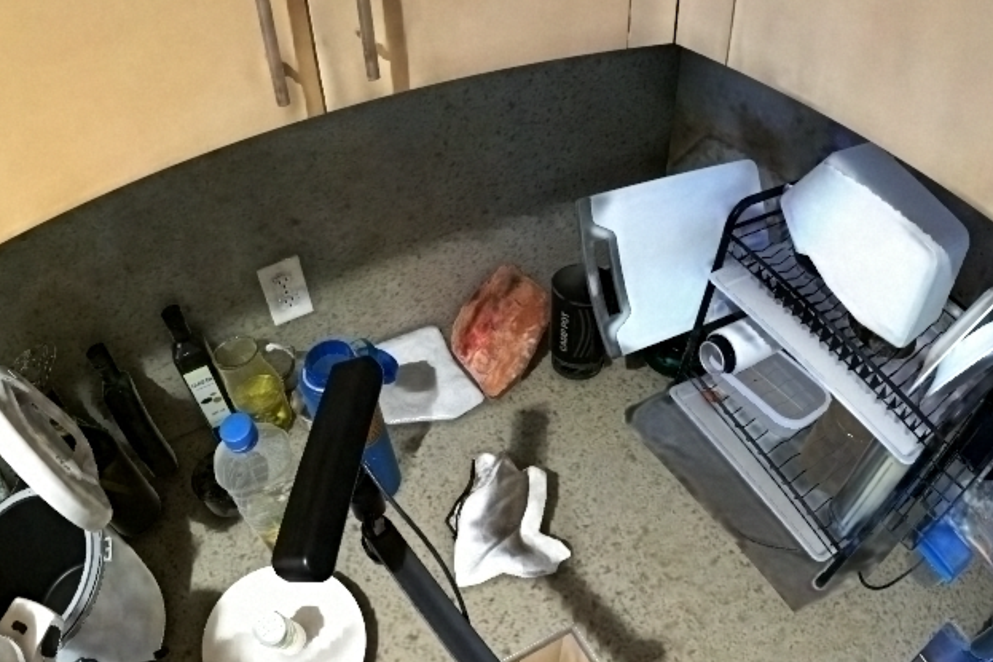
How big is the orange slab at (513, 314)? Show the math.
Actual size ≈ 19.2 cm
Opposite edges: (467, 369), (539, 285)
Apparent size = √((539 − 467)² + (369 − 285)²) = 111 px
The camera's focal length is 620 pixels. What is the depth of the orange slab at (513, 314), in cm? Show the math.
Distance from the camera = focal length × actual size ÷ apparent size = 620 × 19.2 ÷ 111 = 107.2 cm
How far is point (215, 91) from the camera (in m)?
0.442
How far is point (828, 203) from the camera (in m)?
0.665
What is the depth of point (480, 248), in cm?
109.0
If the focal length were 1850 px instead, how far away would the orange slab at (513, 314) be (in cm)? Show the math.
Distance from the camera = focal length × actual size ÷ apparent size = 1850 × 19.2 ÷ 111 = 320.0 cm
